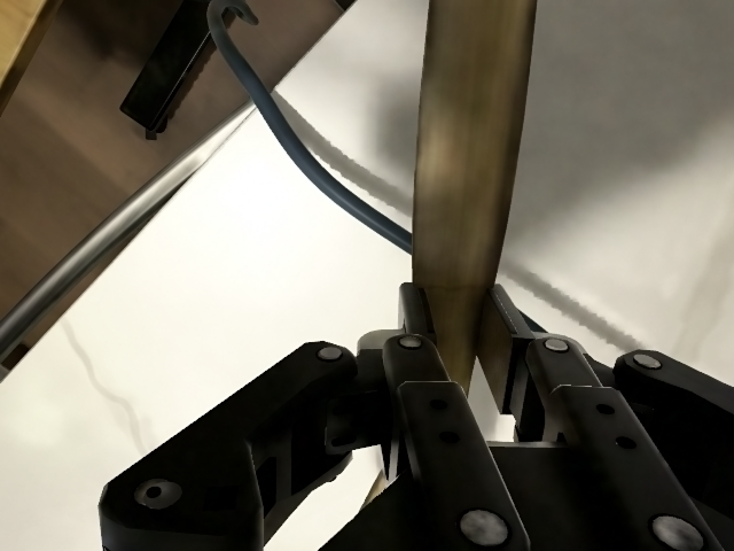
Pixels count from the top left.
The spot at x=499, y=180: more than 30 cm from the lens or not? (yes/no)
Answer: no
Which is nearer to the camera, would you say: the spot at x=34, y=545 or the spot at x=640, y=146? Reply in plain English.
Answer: The spot at x=640, y=146 is nearer the lens.
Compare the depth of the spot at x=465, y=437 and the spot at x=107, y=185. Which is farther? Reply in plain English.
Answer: The spot at x=107, y=185 is deeper.
